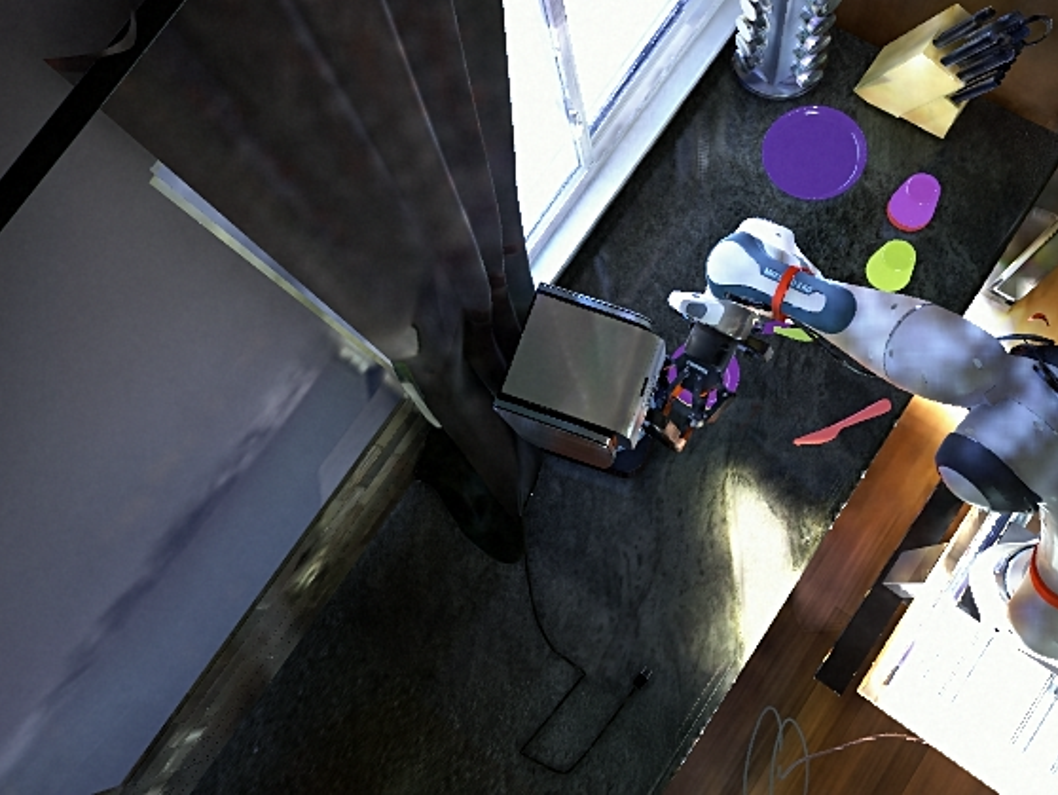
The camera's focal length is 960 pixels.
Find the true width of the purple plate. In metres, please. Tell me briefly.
Best guess: 0.18 m.

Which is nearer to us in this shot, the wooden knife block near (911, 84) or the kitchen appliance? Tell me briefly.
Going with the kitchen appliance.

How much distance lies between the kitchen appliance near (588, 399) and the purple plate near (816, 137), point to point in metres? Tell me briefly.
Estimated: 0.77 m.

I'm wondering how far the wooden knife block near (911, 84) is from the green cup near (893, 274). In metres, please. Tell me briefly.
0.33 m

